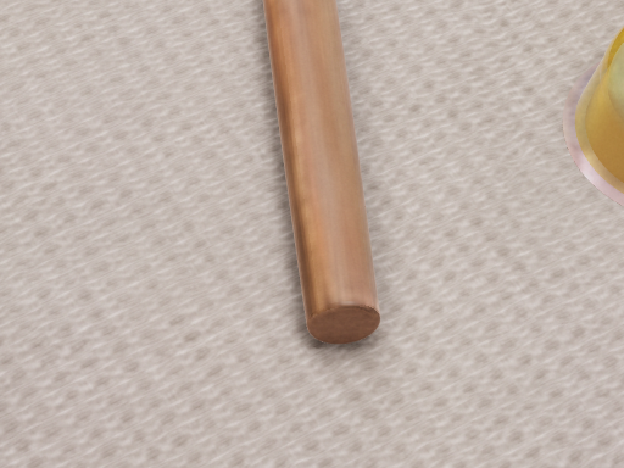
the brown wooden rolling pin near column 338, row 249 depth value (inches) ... 25.6
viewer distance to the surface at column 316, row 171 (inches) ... 26.3
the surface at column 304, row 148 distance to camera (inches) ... 26.6
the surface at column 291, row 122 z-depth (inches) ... 27.0
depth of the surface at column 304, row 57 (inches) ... 27.5
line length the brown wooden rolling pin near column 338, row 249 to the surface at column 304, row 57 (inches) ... 3.3
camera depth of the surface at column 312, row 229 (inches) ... 25.8
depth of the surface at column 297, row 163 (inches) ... 26.5
